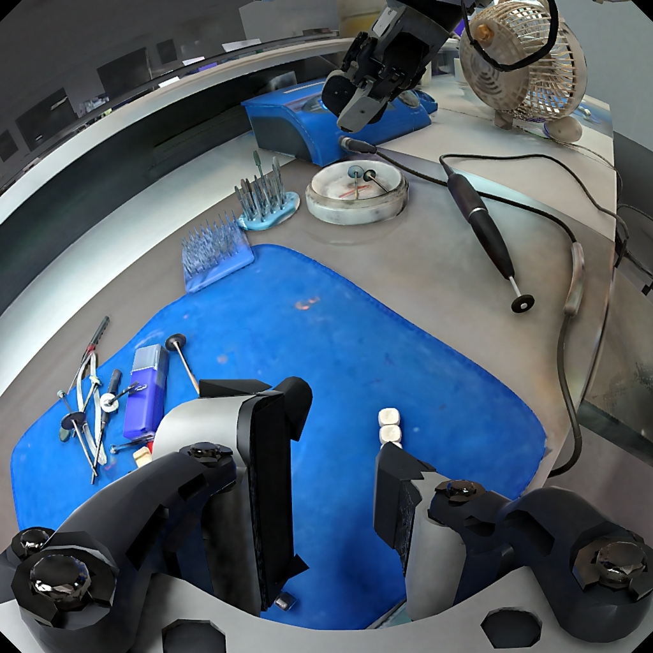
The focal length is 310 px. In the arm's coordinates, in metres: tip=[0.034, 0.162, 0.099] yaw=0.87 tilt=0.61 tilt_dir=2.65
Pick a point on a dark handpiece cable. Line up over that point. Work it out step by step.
Dark handpiece cable: pixel (570, 307)
Going straight down, the gripper lands at: (348, 482)
Offset right in the image ~ 0.147 m
Offset up in the image ~ 0.081 m
Image right, in the arm's axes = (cos(yaw), sin(yaw)) = (cos(0.87), sin(0.87)) = (0.645, 0.764)
Image up, in the arm's axes = (-sin(yaw), cos(yaw)) = (-0.764, 0.645)
Move = offset right * image right + offset up * image up = 0.147 * (0.645, 0.764) + 0.081 * (-0.764, 0.645) = (0.033, 0.165) m
Goal = tip + move = (0.034, 0.162) + (0.033, 0.165) = (0.067, 0.327) m
Length of the move = sqrt(0.033**2 + 0.165**2) = 0.168 m
Lined up to begin with (within 0.02 m)? 0.168 >= 0.02, so no
